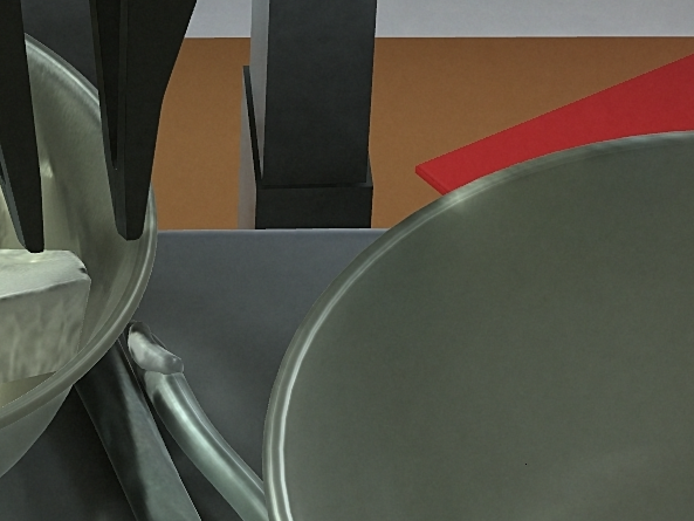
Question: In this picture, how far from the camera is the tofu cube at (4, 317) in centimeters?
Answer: 97.0

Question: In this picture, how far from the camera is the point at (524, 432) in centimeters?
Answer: 100.3

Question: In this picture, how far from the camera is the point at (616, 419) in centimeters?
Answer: 101.3

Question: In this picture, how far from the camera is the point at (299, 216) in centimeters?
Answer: 175.6

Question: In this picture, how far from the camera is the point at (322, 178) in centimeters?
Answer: 174.8

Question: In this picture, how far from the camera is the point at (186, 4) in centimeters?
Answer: 93.4

